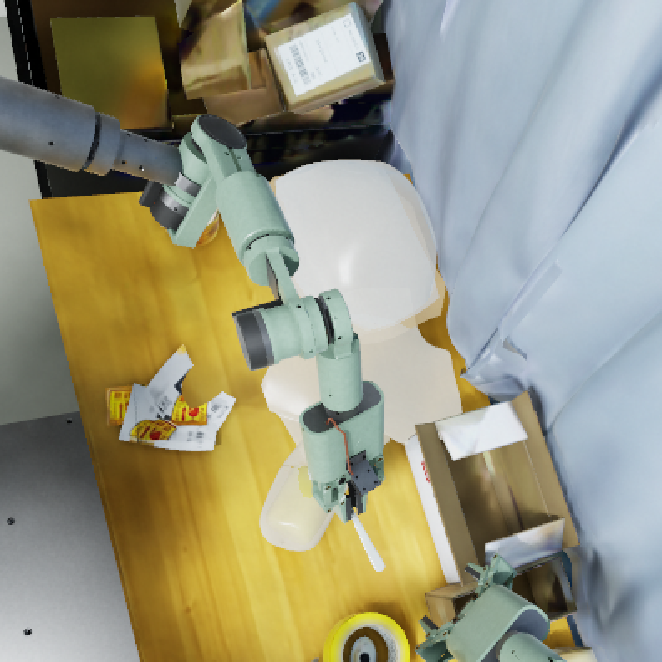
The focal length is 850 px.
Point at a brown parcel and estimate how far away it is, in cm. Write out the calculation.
Pixel: (306, 81)
Edges: (276, 77), (374, 40)
Span in the image = √((374 − 276)² + (77 − 40)²) = 105 px
Real span ≈ 16.3 cm
Depth = focal length × real span / span in the image = 850 × 16.3 / 105 = 132.0 cm
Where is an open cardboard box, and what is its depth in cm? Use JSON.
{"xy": [505, 497], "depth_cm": 130.1}
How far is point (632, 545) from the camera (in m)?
1.06
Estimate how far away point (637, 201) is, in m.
0.78
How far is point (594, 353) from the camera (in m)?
1.04
